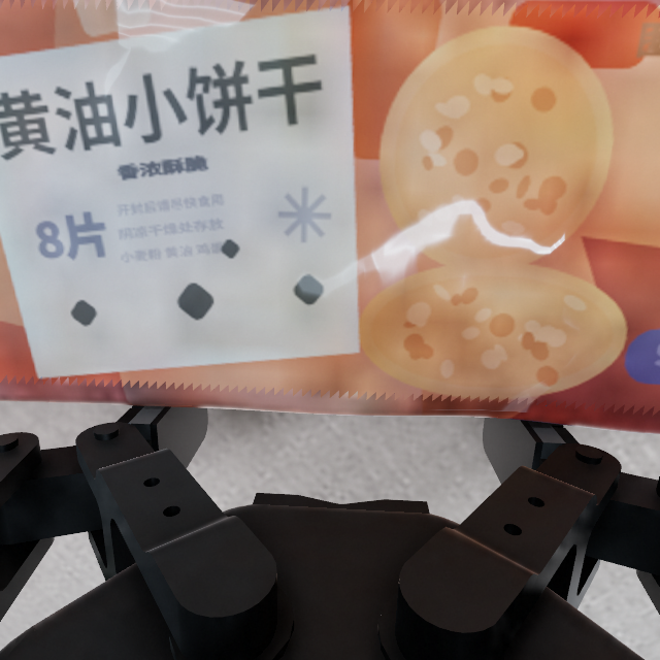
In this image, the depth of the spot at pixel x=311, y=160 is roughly 97 millimetres.
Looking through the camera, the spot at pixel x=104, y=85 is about 97 millimetres away.
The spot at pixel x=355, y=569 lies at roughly 69 millimetres from the camera.
